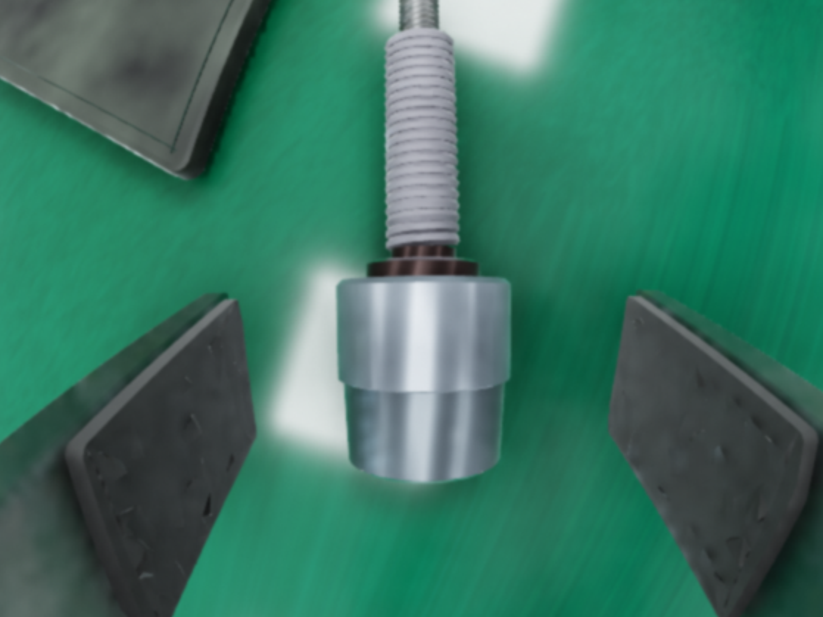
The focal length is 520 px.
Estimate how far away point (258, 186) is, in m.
0.108
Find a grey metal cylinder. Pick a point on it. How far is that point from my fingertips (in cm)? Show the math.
Where the fingertips would meet: pixel (435, 368), depth: about 7.9 cm
Grey metal cylinder: pixel (396, 327), depth: about 8.0 cm
Ahead = object depth - fingertip depth = 8.0 - 7.9 = 0.1 cm
Right of the fingertips: about -0.6 cm
Down from the fingertips: about -0.6 cm
Distance = sqrt(ahead^2 + right^2 + down^2) = sqrt(0.1^2 + (-0.6)^2 + (-0.6)^2) = 0.9 cm
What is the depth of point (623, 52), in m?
0.101
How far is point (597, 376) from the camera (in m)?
0.113
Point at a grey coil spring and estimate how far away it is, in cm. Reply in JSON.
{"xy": [427, 102], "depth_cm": 8.5}
